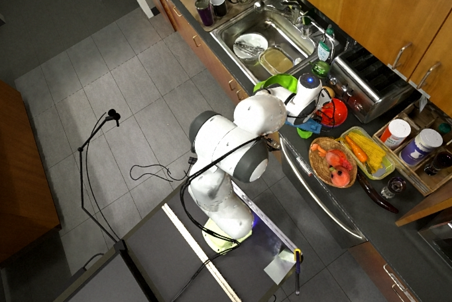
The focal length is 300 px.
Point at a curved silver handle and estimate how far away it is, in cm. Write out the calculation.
Location: (335, 212)
Edge pixels: (280, 154), (355, 244)
Apparent span = √((355 − 280)² + (244 − 154)²) = 117 px
True span ≈ 59.1 cm
Depth = focal length × true span / apparent span = 300 × 59.1 / 117 = 151.5 cm
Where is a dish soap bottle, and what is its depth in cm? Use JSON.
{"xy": [325, 46], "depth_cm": 144.8}
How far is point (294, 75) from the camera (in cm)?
156.3
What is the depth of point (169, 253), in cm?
127.3
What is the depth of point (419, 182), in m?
1.167
